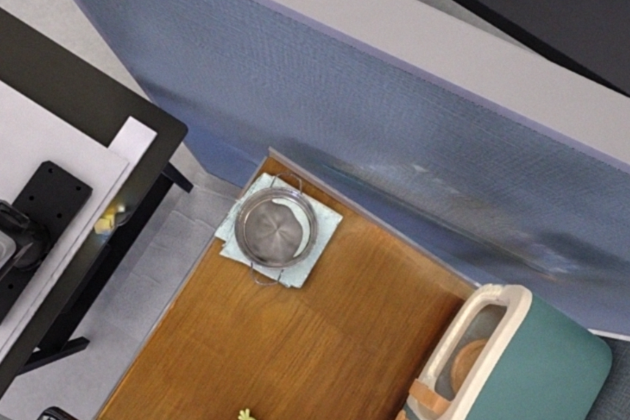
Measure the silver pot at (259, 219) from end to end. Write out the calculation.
Physical span ≈ 10.0 cm
Opposite edges: (243, 255), (309, 202)
Span in the image = sqrt((309 - 243)^2 + (255 - 202)^2) = 85 px
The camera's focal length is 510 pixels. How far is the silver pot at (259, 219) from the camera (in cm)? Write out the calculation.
Depth = focal length * physical span / span in the image = 510 * 10.0 / 85 = 60.0 cm
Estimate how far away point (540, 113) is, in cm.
32.0
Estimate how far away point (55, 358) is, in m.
1.088
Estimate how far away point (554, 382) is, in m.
0.486
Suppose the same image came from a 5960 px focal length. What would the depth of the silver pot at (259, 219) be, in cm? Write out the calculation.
Depth = focal length * physical span / span in the image = 5960 * 10.0 / 85 = 701.2 cm
